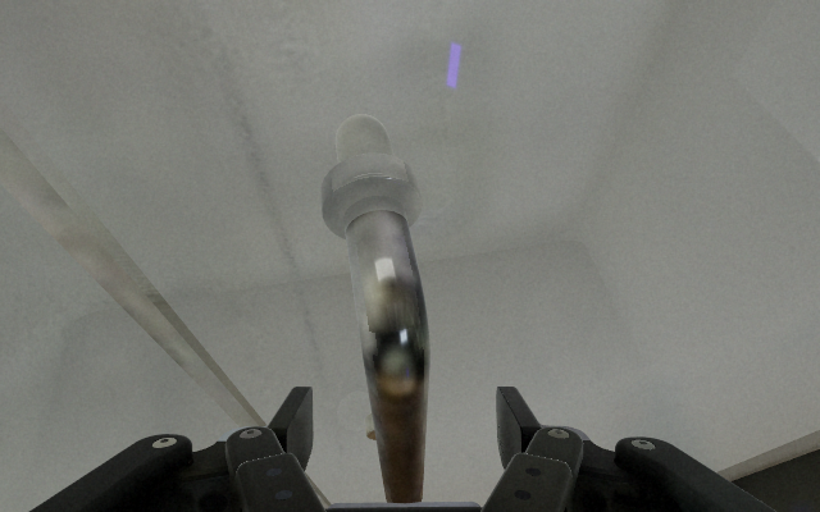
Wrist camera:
* **gripper-closest of point (401, 452) and point (414, 501):** Point (401, 452)
* **point (404, 496) in-plane end effector correction:** 0 centimeters left, 7 centimeters down
* **lens-to-point (404, 496) distance:** 23 centimeters
